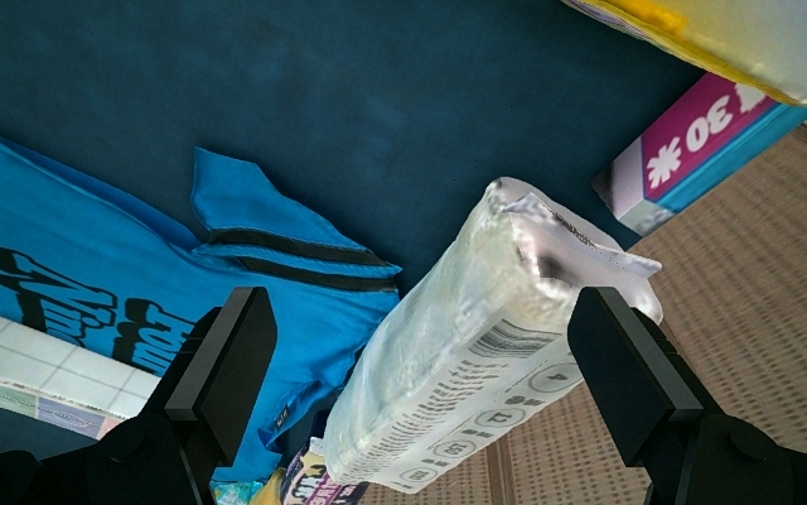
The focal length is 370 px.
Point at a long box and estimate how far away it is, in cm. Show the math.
Location: (646, 182)
Edge pixels: (670, 107), (723, 180)
Size in the image = √((723 − 670)² + (180 − 107)²) = 90 px
True size ≈ 4.5 cm
Depth = focal length × true size / size in the image = 370 × 4.5 / 90 = 18.5 cm
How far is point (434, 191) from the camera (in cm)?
22.5
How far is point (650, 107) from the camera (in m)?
0.186
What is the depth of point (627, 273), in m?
0.193
